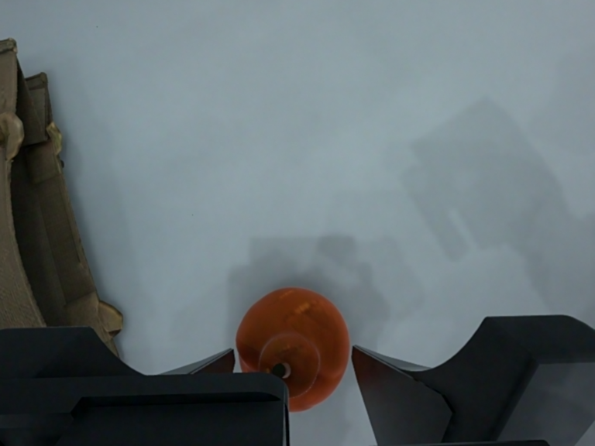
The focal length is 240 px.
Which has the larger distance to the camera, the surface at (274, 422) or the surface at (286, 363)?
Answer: surface at (286, 363)
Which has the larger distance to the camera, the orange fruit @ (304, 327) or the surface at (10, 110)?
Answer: surface at (10, 110)
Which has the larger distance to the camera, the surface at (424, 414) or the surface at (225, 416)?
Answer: surface at (424, 414)
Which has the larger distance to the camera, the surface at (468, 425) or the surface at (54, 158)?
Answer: surface at (54, 158)
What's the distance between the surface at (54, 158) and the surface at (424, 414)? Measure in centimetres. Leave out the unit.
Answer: 33.1
